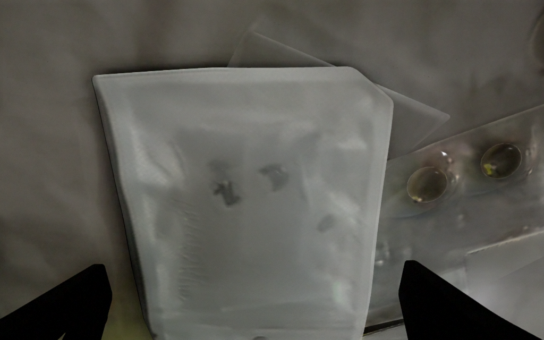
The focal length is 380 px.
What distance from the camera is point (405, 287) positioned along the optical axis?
0.363 ft

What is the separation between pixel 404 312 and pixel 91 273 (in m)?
0.090

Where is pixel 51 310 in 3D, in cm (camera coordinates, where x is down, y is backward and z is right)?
(3.2, -8.7, -5.0)

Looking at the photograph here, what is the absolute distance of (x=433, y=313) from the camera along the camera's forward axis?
9.2cm

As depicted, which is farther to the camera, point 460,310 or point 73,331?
point 73,331

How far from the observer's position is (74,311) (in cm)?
9.7

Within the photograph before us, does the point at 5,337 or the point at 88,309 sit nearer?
the point at 5,337

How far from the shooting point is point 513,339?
0.069m

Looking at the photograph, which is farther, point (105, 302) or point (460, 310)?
point (105, 302)

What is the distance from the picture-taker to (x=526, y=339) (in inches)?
2.73

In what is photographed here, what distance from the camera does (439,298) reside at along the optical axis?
0.290 ft

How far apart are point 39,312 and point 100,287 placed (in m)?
0.028

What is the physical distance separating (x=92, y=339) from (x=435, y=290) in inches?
3.62

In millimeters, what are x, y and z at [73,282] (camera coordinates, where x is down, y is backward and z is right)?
(29, -99, -52)

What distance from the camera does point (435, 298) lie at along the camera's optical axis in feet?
0.296

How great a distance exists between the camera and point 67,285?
0.320 feet

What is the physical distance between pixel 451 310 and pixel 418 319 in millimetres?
20
